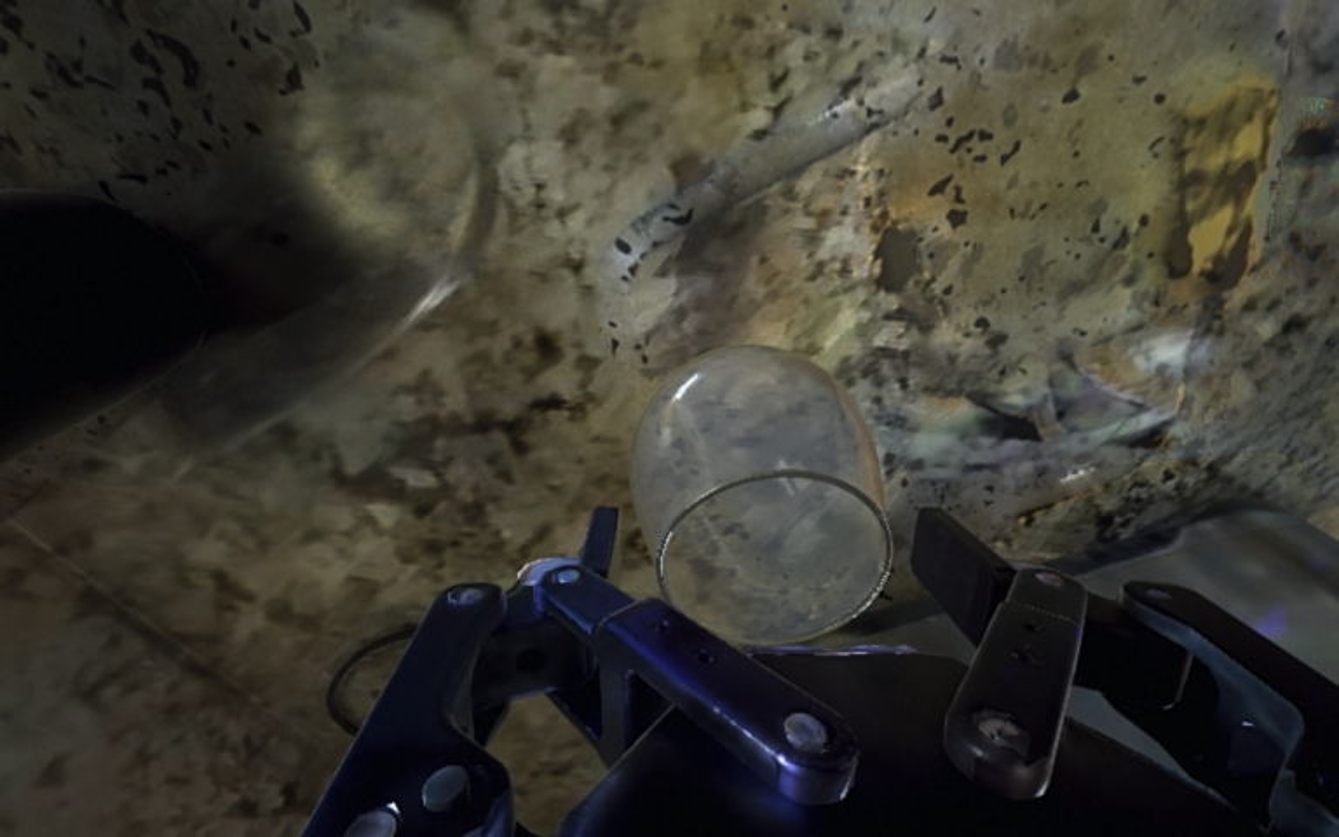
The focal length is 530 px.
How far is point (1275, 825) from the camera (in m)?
0.068
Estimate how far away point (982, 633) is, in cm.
12.1
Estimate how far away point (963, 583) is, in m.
0.129
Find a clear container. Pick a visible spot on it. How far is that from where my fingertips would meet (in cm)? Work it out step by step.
Where the fingertips would meet: at (761, 517), depth ≈ 16.8 cm
Clear container: at (727, 496), depth ≈ 23.2 cm
Forward = object depth − fingertip depth = 23.2 − 16.8 = 6.4 cm
Right of the fingertips ≈ -0.3 cm
Down from the fingertips ≈ 0.3 cm
Distance = √(forward² + right² + down²) = √(6.4² + (-0.3)² + 0.3²) = 6.4 cm
